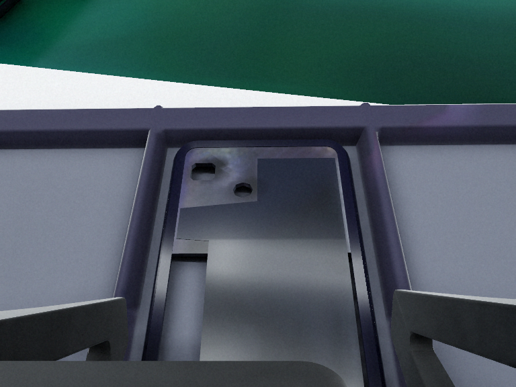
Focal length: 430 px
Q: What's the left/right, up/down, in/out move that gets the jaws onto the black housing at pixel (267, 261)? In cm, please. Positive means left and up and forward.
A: [-0.3, 0.8, 2.4]
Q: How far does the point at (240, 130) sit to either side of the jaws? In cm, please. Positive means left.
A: 0.7
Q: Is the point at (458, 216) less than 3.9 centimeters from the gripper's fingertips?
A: no
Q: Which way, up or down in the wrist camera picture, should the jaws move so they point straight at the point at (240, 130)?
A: up
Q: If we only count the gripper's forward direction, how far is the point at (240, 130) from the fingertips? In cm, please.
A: 6.8
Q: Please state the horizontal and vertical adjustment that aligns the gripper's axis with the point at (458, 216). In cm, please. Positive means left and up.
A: [-7.6, 1.9]
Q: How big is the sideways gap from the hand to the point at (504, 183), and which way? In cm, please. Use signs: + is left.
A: -9.8
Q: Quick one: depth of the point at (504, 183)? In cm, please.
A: 17.2
